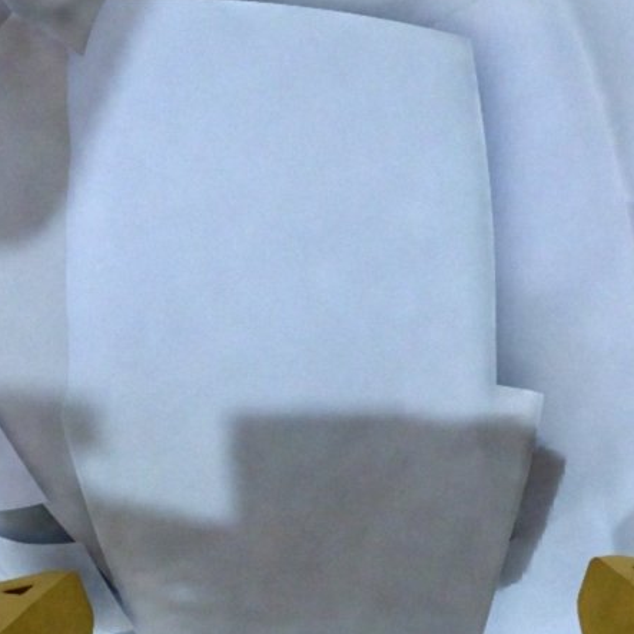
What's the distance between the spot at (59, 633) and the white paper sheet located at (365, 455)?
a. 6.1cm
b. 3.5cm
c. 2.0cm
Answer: a
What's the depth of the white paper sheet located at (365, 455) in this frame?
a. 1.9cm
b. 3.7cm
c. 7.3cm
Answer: c
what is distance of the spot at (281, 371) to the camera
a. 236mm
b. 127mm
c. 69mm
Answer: c
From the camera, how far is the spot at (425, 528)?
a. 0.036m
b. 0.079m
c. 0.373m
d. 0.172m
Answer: b
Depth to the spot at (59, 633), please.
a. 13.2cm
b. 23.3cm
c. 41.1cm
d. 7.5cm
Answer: d
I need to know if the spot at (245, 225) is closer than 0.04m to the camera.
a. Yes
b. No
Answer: b
